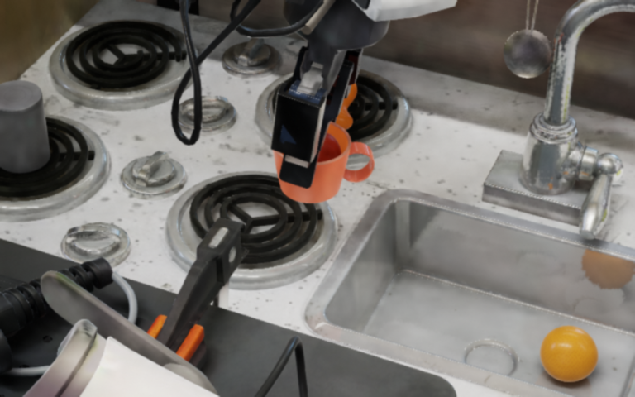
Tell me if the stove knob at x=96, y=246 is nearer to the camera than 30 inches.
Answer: Nope.
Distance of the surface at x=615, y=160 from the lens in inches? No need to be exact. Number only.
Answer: 45
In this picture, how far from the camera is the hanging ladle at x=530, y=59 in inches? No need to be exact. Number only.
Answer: 48
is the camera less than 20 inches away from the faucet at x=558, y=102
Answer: Nope.
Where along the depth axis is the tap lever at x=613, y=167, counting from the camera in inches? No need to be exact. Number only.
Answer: 45
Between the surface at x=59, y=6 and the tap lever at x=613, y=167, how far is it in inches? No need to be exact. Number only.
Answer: 21
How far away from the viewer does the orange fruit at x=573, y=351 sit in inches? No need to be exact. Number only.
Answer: 43
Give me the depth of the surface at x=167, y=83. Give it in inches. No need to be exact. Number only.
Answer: 51
